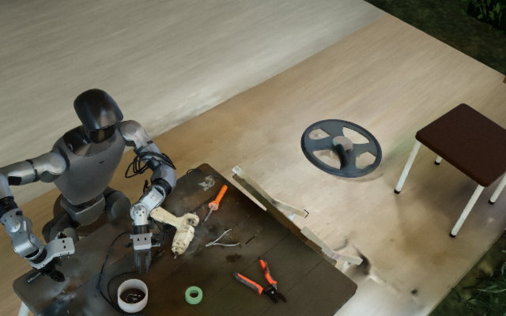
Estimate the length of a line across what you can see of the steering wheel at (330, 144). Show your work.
Real size ≈ 47.9 cm
Edges: (302, 135), (380, 161)
Apparent size = √((380 - 302)² + (161 - 135)²) = 82 px
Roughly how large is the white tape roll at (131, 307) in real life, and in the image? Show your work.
Real size ≈ 9.8 cm
Edges: (132, 279), (132, 312)
Apparent size = 312 - 279 = 33 px
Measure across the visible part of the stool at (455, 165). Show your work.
Real size ≈ 42.1 cm
Edges: (415, 134), (483, 187)
Apparent size = √((483 - 415)² + (187 - 134)²) = 86 px
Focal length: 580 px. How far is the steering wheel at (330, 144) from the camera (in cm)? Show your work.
Depth = focal length · real size / apparent size = 580 · 47.9 / 82 = 338.8 cm
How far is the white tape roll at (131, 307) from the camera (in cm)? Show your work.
Depth = focal length · real size / apparent size = 580 · 9.8 / 33 = 172.2 cm
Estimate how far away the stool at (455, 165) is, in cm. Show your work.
Depth = focal length · real size / apparent size = 580 · 42.1 / 86 = 283.9 cm
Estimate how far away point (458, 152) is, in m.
2.909
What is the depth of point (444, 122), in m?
3.069
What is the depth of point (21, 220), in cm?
149.1
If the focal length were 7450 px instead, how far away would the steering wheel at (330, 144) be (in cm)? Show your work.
Depth = focal length · real size / apparent size = 7450 · 47.9 / 82 = 4351.9 cm
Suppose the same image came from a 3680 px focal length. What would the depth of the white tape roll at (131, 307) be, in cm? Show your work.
Depth = focal length · real size / apparent size = 3680 · 9.8 / 33 = 1092.8 cm
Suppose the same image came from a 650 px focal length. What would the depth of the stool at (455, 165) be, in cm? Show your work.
Depth = focal length · real size / apparent size = 650 · 42.1 / 86 = 318.2 cm
